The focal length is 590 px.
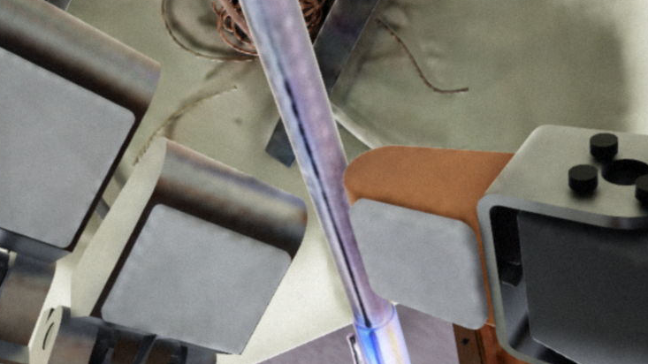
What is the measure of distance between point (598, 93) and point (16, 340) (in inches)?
5.88

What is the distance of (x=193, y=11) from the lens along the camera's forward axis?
0.15 metres

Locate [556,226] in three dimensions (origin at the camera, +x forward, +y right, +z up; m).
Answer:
(0.082, 0.032, -0.006)

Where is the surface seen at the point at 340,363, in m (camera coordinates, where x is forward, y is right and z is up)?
(1.422, 0.040, -0.438)

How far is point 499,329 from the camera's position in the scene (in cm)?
10.2

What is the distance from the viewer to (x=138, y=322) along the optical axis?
0.10m

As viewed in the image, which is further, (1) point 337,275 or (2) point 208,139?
(1) point 337,275

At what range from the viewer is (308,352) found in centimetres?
140.4

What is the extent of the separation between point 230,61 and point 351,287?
0.07 meters

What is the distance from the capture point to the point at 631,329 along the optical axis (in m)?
0.08

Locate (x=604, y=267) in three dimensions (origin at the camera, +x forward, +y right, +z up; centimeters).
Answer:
(7.8, 3.7, -1.1)

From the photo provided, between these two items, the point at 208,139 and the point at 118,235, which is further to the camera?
the point at 208,139

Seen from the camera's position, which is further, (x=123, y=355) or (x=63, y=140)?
(x=123, y=355)

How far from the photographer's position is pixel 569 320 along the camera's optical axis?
90mm

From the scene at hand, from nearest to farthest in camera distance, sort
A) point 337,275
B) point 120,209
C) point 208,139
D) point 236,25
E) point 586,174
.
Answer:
point 586,174 → point 120,209 → point 236,25 → point 208,139 → point 337,275

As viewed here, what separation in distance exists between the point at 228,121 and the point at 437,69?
6.1cm

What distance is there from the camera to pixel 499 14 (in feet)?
0.49

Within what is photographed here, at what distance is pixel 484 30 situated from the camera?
15.2 cm

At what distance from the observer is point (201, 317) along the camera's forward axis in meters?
0.10

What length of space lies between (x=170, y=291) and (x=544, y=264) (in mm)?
59

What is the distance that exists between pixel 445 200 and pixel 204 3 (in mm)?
89

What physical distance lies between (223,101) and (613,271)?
0.12 meters

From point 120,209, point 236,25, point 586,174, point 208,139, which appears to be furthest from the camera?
point 208,139
